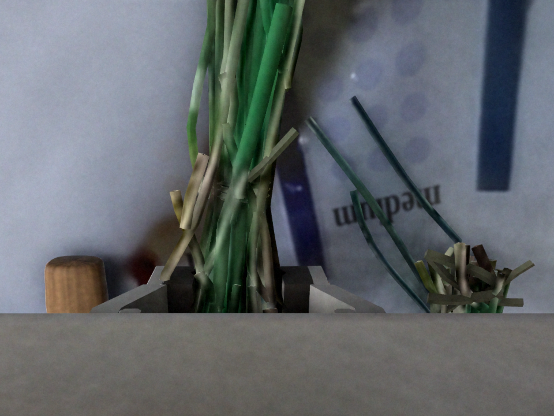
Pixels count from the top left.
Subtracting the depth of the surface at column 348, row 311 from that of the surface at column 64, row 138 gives 6.6 centimeters.
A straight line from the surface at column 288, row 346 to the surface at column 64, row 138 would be 15.0 centimeters long.
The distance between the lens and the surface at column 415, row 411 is 6.7 centimeters.
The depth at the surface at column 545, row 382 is 7.6 centimeters.
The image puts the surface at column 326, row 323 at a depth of 9.0 centimeters.
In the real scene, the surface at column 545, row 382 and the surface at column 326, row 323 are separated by 3.9 centimeters, point to point.
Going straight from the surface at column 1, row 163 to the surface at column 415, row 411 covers 19.7 centimeters.
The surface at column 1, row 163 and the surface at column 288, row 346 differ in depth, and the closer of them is the surface at column 288, row 346.
